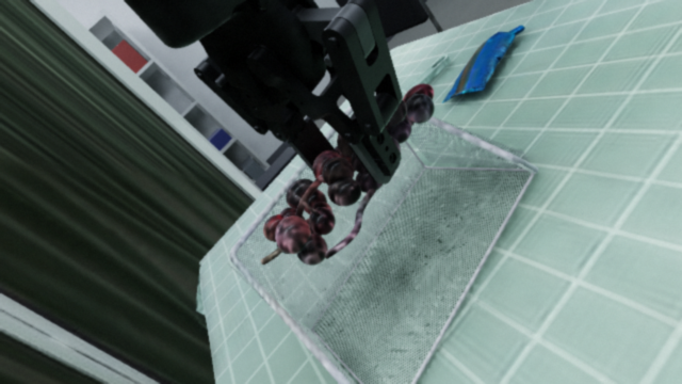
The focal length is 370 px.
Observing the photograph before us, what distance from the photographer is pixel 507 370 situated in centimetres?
19.9

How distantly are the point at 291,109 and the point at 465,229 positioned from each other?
0.524ft

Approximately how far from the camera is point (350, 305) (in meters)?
0.324

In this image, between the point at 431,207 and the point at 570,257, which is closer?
the point at 570,257

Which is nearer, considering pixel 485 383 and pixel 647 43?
pixel 485 383

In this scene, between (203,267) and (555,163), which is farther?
(203,267)

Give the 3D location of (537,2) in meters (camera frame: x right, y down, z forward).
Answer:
(0.257, -0.247, 0.484)

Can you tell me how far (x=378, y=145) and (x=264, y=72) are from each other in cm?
7.2

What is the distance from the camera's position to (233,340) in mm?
419

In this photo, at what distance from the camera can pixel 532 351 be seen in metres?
0.197

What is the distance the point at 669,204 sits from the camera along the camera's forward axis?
0.201 m

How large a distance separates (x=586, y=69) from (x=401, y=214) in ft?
0.677

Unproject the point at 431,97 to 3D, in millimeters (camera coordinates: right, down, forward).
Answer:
(63, -66, 259)

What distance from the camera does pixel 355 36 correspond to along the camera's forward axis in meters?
0.145

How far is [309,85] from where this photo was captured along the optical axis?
7.33 inches

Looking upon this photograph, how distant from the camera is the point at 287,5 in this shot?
157 mm

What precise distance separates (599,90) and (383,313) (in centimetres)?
24.8
